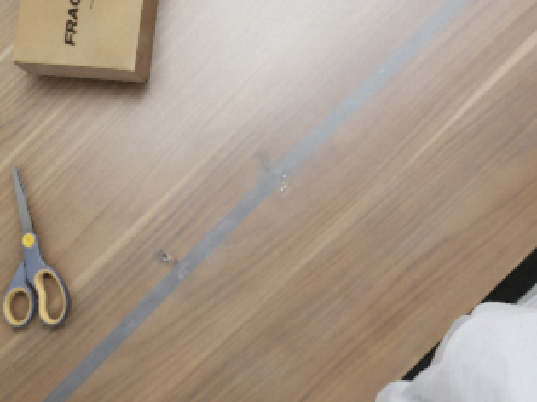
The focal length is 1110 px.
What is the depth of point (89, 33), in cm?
132.9
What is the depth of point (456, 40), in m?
1.352
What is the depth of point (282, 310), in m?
1.322
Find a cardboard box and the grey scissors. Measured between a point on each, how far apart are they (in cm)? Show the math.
Cardboard box: pixel (72, 29), depth ≈ 133.2 cm
Grey scissors: pixel (33, 269), depth ≈ 136.1 cm
Difference across the image ≈ 29.9 cm
Depth difference = 136.1 − 133.2 = 2.9 cm
Total distance = √(difference across the image² + depth difference²) = √(29.9² + 2.9²) = 30.0 cm
